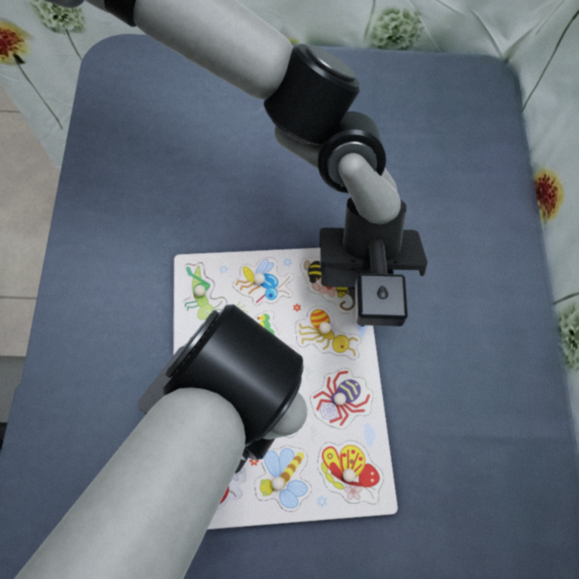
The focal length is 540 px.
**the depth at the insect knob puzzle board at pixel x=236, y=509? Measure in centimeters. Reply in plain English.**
It's about 52.4 cm away.

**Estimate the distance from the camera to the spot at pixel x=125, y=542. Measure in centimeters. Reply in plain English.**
Depth: 21.4 cm.

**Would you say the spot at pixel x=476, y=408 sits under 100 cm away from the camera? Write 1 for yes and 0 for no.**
1

